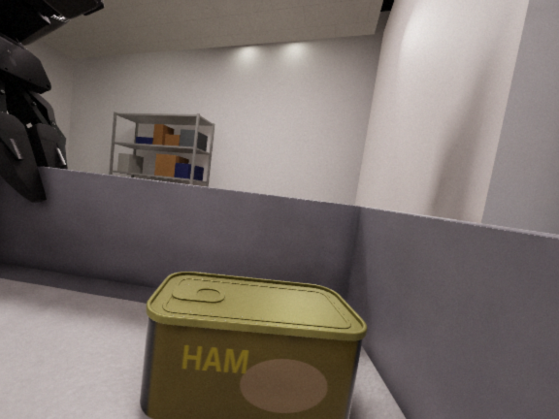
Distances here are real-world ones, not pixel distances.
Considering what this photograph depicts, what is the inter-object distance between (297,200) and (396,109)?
165.5 centimetres

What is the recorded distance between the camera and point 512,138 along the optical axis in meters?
0.555

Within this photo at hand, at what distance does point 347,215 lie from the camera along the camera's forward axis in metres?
0.231

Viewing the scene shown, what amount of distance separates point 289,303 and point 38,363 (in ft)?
0.462

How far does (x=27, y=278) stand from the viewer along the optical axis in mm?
200

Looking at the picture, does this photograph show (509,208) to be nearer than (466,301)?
No

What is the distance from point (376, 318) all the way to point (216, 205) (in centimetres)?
15.7

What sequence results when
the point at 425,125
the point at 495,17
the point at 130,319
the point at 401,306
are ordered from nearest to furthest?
the point at 401,306, the point at 130,319, the point at 495,17, the point at 425,125

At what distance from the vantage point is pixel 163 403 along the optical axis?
100 millimetres

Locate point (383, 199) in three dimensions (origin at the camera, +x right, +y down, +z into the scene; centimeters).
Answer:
(60.6, -5.9, 154.2)

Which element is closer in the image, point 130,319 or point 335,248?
point 130,319

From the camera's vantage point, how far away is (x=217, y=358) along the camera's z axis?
0.103 meters

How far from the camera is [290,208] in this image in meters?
0.228

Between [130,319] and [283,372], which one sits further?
[130,319]

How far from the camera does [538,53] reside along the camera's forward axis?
1.778ft

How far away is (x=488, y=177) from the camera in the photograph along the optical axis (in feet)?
1.877

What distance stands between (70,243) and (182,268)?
0.121m

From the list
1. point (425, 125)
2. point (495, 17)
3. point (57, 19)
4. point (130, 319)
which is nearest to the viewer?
point (130, 319)

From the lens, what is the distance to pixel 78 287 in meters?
0.202

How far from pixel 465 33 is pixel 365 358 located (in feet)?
3.339

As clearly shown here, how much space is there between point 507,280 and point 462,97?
85.9 cm

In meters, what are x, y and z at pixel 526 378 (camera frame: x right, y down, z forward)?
(0.071, 0.050, 0.080)

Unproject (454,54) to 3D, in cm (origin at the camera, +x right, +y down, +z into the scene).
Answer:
(55.0, -49.8, 85.5)
